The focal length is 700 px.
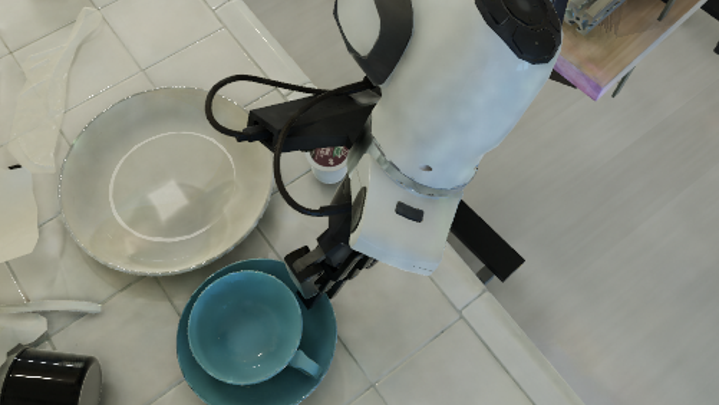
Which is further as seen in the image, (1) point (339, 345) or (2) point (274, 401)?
(1) point (339, 345)

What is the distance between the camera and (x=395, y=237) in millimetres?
473

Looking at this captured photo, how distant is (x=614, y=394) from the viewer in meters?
1.570

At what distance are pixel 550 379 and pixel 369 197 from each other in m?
0.314

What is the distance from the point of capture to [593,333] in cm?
162.6

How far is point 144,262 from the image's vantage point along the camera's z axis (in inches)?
27.63

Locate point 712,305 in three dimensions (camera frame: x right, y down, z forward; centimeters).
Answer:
(84.2, 24.4, 166.0)

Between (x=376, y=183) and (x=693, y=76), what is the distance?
176.1 centimetres

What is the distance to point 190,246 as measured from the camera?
0.717 metres

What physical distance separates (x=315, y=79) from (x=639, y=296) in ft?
3.282

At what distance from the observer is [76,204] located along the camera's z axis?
28.40 inches

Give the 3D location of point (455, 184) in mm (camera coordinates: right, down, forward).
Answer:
(67, -13, 488)

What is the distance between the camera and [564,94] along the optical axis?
75.06 inches

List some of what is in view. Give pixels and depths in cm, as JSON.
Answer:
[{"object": "small black pot", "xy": [75, 382], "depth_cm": 59.7}, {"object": "plate", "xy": [168, 207], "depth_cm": 73.6}, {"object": "blue cup", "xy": [237, 343], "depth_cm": 67.2}]

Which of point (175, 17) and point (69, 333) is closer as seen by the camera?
point (69, 333)

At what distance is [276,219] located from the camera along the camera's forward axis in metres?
0.740

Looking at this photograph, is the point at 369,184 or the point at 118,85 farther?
the point at 118,85

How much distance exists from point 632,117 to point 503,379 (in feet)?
4.616
